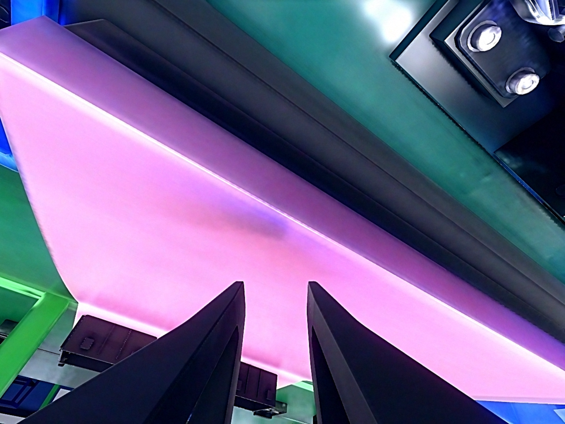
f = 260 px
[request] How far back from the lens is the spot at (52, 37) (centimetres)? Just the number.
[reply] 8.6
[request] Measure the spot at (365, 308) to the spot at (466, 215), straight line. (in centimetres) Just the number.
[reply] 13.8
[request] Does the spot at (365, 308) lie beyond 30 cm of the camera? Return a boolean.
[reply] false
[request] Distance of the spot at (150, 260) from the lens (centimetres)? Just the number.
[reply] 16.4
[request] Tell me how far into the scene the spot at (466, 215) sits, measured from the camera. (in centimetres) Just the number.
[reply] 22.3
